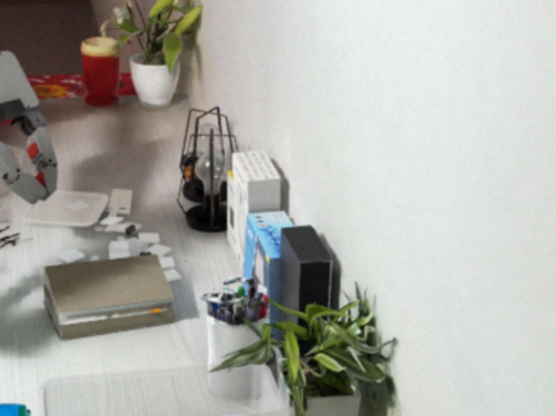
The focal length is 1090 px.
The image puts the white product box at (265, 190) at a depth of 5.6 ft.
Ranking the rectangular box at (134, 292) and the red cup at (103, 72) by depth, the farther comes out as the red cup.
